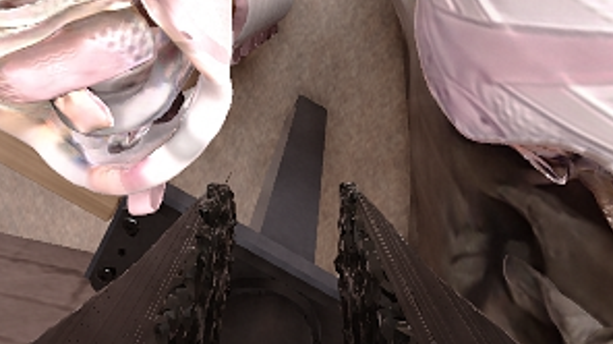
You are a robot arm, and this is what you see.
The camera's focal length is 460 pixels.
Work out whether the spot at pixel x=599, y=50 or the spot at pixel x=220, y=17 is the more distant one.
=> It's the spot at pixel x=220, y=17.
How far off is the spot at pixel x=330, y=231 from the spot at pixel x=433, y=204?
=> They're about 185 millimeters apart.
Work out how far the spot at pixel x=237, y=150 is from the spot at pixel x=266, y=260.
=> Close to 393 millimeters.
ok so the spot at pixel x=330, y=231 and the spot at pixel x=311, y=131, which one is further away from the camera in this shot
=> That's the spot at pixel x=330, y=231.
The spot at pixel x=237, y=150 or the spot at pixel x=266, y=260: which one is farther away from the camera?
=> Probably the spot at pixel x=237, y=150.
